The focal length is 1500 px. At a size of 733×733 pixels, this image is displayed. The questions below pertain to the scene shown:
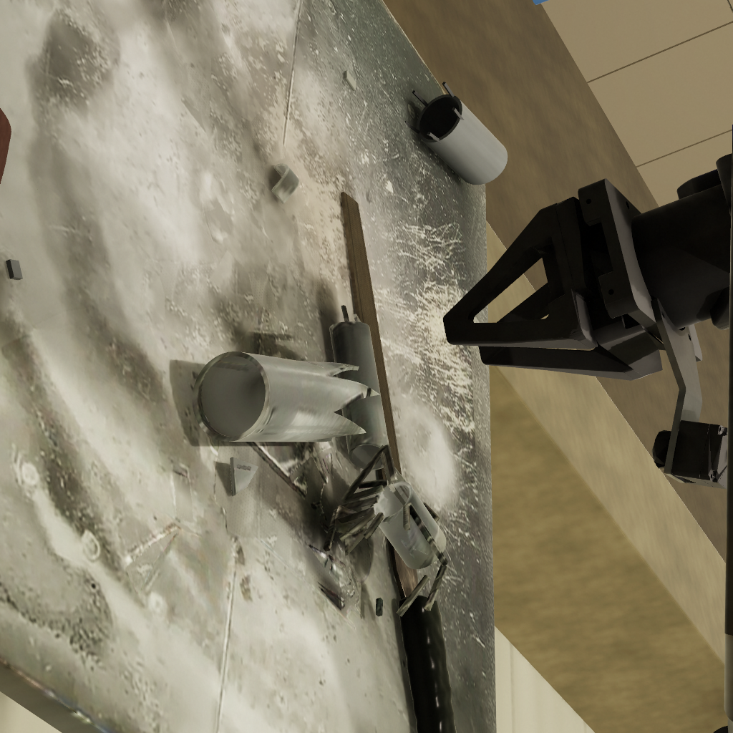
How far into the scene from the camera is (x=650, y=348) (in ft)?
2.333

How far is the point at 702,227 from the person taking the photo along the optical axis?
667 mm

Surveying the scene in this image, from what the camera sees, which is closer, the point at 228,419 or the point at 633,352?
the point at 228,419

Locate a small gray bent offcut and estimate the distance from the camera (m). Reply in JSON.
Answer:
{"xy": [285, 187], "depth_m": 0.776}

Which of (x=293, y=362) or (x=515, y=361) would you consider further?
(x=515, y=361)

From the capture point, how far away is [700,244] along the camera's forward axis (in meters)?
0.666

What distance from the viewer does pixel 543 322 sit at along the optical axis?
684 mm

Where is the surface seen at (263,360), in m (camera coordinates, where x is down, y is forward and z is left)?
(-0.003, 0.629, 0.043)

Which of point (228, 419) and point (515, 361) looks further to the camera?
point (515, 361)

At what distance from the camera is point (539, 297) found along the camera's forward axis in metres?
0.752

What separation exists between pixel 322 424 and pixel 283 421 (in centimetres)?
3.8

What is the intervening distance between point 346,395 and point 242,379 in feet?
0.166

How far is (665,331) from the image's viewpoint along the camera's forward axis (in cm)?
67.1

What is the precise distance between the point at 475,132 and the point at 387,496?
35.5cm

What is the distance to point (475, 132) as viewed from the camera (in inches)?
39.38

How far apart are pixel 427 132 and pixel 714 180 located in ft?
1.173

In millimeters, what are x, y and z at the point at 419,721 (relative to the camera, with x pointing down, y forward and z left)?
(171, 721, -25)

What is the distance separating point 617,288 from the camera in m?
0.655
